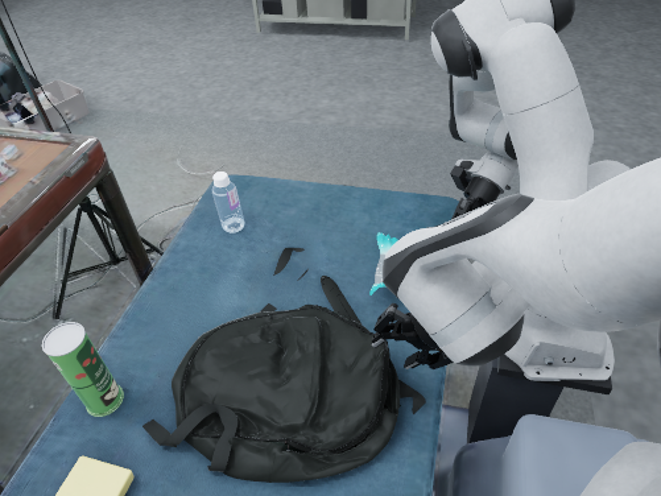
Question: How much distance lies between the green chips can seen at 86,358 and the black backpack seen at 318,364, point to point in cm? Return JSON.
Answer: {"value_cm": 41}

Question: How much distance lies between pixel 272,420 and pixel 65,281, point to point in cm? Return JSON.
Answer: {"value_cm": 154}

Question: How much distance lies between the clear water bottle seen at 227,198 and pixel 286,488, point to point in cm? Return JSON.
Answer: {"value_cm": 68}

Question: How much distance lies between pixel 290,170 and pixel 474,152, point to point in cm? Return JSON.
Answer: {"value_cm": 103}

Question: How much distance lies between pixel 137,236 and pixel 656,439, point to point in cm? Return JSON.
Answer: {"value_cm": 195}

